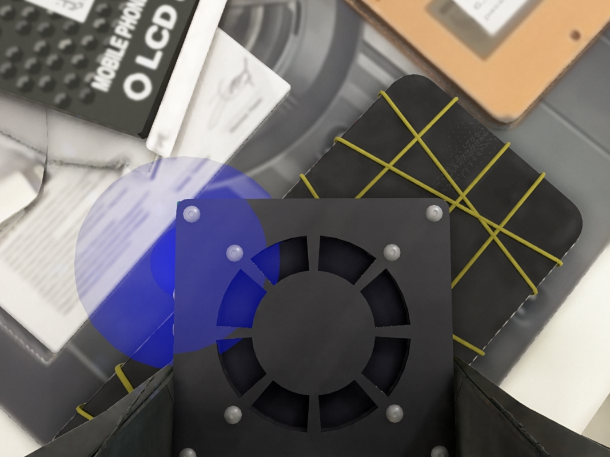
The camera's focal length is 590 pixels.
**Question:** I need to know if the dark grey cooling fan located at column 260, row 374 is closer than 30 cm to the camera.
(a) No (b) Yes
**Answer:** (b)

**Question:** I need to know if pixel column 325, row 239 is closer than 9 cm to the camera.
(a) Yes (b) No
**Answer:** (b)

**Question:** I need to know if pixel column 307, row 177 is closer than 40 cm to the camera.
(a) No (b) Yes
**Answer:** (b)

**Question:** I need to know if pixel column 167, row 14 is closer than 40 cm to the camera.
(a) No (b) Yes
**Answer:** (b)

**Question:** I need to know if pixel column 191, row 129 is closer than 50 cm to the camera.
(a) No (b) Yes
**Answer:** (b)

